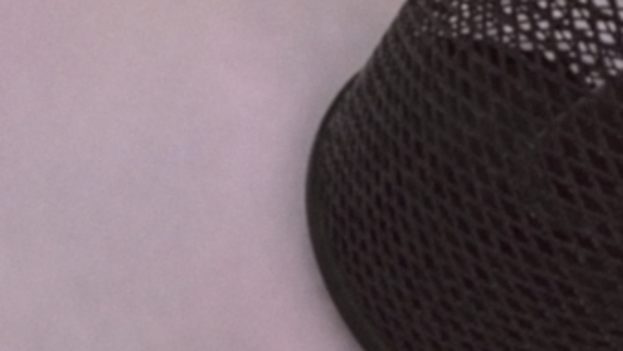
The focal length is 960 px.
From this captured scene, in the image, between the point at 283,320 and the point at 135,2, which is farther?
the point at 135,2

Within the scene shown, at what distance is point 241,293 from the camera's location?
0.15 metres

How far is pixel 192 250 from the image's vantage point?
0.507 ft

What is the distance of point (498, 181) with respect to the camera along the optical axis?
0.18 metres

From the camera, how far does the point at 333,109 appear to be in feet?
0.56

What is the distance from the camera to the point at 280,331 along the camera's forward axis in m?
0.15

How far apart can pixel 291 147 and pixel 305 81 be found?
0.02 meters

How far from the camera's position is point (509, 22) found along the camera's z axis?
10.7 cm

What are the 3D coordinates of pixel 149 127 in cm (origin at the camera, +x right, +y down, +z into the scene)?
(-2.7, -0.8, 16.4)

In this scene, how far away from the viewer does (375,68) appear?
146mm

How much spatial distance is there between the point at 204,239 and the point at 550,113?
69 millimetres

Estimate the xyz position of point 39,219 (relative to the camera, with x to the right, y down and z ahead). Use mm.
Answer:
(-40, 6, 149)

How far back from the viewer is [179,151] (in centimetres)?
16.3

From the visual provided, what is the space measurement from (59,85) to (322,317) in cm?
5.8

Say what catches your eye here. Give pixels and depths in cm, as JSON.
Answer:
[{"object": "black mesh cup", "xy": [590, 309], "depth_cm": 11.7}]
